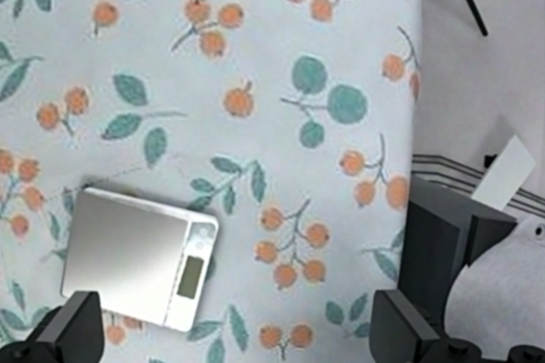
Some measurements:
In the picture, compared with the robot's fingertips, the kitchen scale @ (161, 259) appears higher.
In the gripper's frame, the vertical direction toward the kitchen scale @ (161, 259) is down.
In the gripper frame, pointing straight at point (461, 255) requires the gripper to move down.
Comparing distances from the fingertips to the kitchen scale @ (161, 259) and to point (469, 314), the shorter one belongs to the kitchen scale @ (161, 259).
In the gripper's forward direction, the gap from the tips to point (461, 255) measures 25.2 centimeters.
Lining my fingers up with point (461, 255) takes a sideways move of 21.5 centimeters right.
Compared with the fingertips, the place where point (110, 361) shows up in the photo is lower.
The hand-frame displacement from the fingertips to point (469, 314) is 20.9 centimeters right, 10.2 centimeters down and 21.1 centimeters forward.
